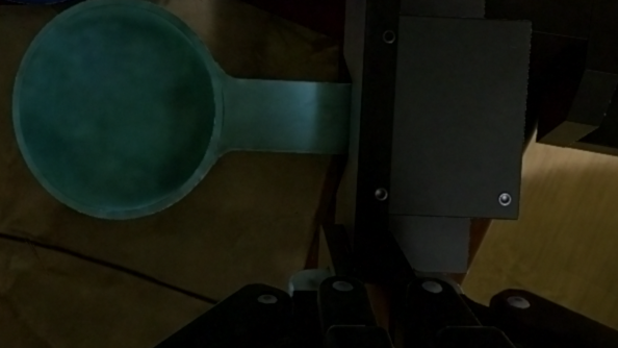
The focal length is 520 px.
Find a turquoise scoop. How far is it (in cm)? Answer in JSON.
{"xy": [82, 87], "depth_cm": 19.4}
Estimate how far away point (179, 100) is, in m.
0.19
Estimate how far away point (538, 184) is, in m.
0.37
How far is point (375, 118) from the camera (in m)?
0.14
